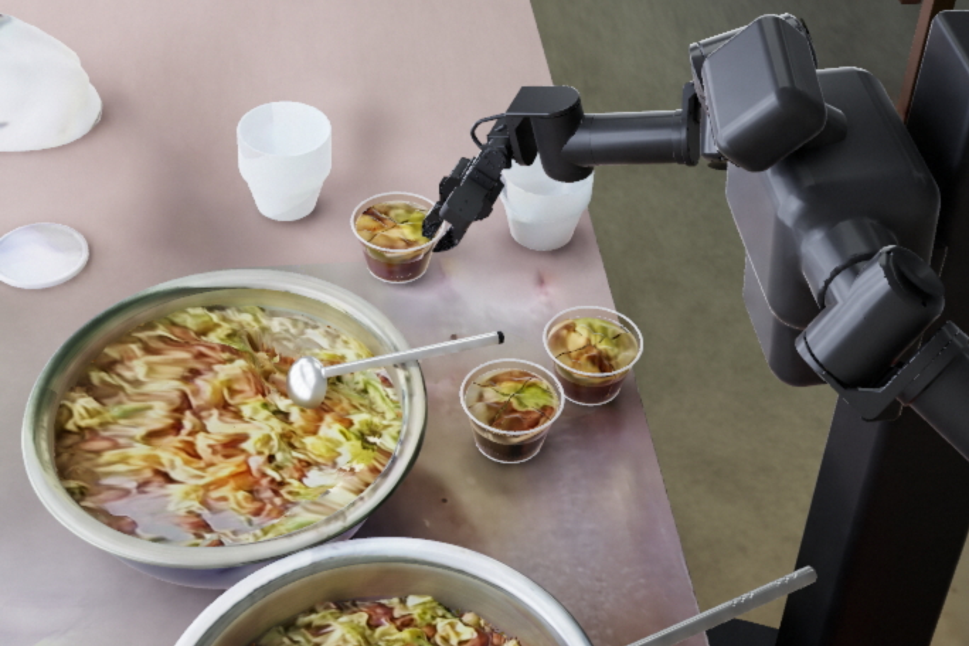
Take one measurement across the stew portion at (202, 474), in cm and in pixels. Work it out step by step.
Physical size ≈ 10.5 cm
Edge pixels: (168, 486), (249, 459)
Size in the image = sqrt((249 - 168)^2 + (486 - 459)^2) = 85 px
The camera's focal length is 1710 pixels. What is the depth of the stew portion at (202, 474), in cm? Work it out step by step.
Distance = focal length * physical size / size in the image = 1710 * 10.5 / 85 = 211.2 cm
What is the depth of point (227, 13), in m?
3.251
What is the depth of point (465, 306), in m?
2.657
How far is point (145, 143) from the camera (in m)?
2.919
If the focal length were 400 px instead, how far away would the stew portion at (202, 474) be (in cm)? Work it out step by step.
Distance = focal length * physical size / size in the image = 400 * 10.5 / 85 = 49.4 cm
